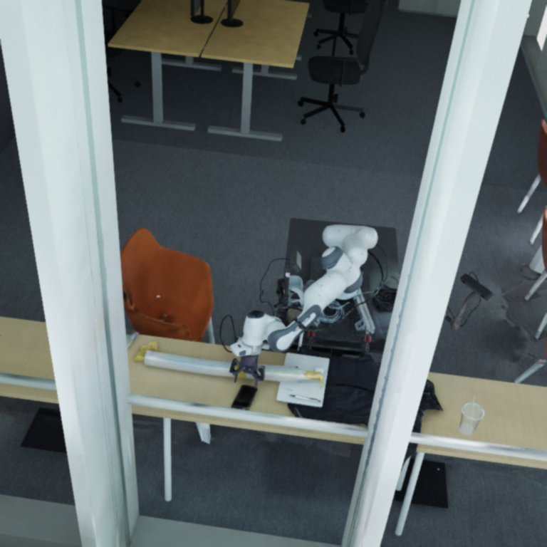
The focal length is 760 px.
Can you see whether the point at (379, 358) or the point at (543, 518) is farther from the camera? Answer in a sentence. I think the point at (379, 358).
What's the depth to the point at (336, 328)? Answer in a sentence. It's roughly 360 centimeters from the lens.
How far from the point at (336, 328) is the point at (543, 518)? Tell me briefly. About 141 centimeters apart.
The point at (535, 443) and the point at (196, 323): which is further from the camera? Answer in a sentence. The point at (196, 323) is farther.
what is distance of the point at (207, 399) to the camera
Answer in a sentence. It's roughly 327 centimeters from the lens.
